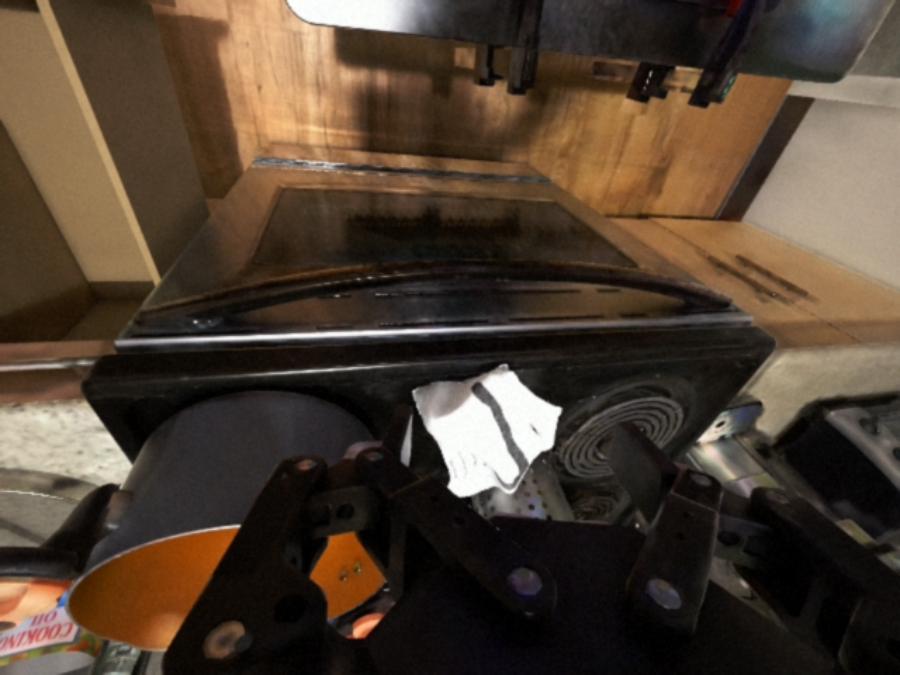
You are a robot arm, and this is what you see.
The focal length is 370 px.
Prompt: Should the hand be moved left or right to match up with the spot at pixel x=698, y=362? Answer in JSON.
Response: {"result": "right"}

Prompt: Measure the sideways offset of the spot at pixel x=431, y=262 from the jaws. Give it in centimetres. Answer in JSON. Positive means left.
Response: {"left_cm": 4.8}

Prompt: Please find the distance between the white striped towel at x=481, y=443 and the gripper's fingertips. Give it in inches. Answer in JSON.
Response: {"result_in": 7.1}

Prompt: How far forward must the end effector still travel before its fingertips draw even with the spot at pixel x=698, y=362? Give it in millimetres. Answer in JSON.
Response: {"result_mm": 301}

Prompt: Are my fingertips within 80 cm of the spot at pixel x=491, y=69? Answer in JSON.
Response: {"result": true}

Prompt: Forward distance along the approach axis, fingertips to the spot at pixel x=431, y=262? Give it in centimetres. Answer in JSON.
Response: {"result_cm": 24.5}

